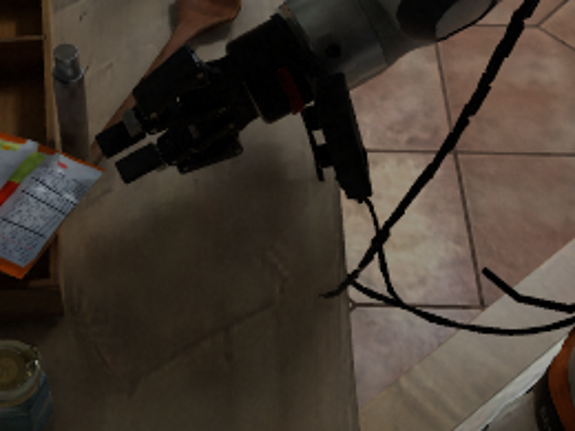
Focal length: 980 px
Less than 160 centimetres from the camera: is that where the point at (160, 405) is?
yes
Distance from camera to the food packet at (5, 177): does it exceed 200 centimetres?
no
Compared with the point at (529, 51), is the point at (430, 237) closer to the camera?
yes
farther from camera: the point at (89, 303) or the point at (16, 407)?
point at (89, 303)
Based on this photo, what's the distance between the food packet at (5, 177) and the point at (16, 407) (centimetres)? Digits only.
19.3
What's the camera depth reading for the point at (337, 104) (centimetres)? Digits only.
70.1
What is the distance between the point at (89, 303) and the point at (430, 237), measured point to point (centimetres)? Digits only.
126.7
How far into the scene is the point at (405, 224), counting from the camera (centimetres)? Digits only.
199.6
